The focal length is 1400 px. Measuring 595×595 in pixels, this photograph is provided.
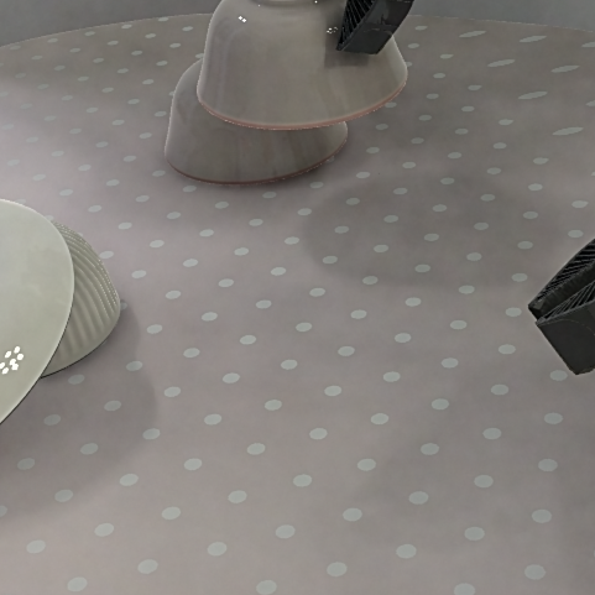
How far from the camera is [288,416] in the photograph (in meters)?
0.690

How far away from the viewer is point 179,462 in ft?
2.198

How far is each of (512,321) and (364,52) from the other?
169 mm

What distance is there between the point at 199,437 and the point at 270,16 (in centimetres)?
24.5

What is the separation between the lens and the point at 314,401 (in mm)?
698

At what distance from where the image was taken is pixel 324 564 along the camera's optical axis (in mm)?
600

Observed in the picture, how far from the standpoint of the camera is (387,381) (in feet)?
2.314

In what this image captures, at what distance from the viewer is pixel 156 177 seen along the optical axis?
925 millimetres

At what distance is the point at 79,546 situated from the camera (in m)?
0.628

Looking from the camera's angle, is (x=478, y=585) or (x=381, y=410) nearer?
(x=478, y=585)

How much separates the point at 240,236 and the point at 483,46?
30.6 cm

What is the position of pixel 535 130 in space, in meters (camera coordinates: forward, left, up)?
(0.921, -0.157, 0.110)

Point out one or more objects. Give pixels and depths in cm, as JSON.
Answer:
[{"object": "pinkish-grey bowl", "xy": [245, 52], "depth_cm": 77.8}]

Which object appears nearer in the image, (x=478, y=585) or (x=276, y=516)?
(x=478, y=585)

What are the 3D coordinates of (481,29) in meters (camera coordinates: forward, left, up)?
(1.075, -0.142, 0.207)

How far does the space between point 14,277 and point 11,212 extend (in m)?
0.059

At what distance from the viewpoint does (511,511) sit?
614 millimetres
